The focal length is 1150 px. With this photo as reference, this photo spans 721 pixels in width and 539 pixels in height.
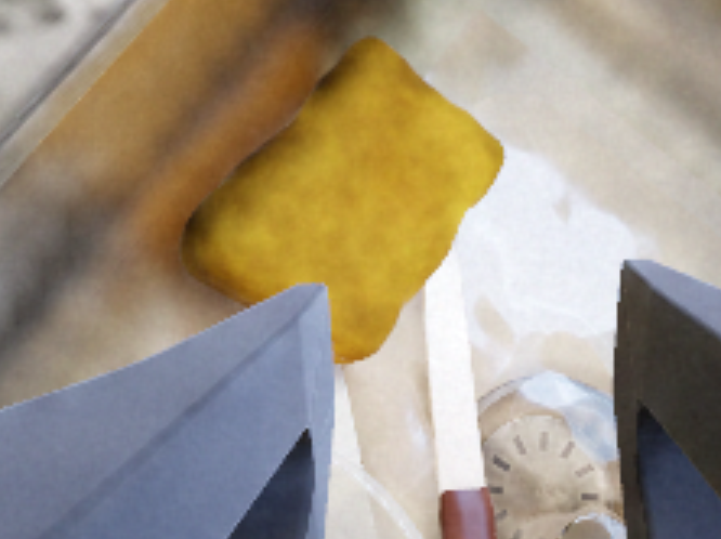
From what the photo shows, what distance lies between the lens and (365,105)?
1.047 ft

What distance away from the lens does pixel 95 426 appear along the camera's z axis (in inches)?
2.29

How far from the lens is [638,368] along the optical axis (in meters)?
0.089

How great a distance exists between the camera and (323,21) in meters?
0.343

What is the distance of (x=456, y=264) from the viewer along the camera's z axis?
0.347 m

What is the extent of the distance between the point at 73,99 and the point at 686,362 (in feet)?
0.475

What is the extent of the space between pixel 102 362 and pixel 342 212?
7.5 cm

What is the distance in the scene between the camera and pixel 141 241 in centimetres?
31.5

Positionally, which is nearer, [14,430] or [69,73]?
[14,430]

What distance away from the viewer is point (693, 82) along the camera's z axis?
0.380 meters

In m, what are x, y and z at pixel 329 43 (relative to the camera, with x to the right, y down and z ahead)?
(-0.009, -0.068, 0.347)

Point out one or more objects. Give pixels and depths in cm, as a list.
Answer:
- yellow sponge (391, 222): 31.5 cm

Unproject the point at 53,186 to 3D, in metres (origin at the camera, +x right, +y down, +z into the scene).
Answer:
(-0.062, -0.017, 0.241)

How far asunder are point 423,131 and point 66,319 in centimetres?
10.8

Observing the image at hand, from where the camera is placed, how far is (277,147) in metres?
0.310
